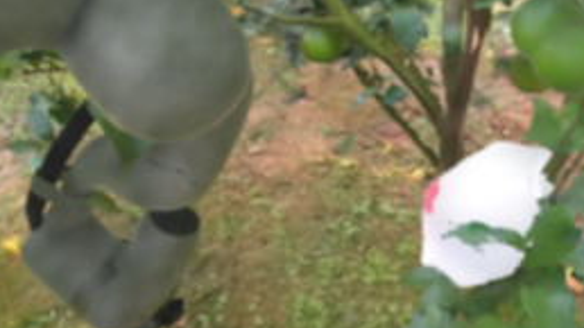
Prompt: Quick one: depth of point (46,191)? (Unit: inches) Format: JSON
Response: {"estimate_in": 19.7}

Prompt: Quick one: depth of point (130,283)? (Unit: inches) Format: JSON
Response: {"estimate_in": 21.2}

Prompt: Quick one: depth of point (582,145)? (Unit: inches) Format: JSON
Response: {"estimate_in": 9.2}

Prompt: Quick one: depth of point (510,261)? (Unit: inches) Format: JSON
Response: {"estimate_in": 10.2}

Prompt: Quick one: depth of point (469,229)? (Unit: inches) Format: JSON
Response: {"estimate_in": 10.0}

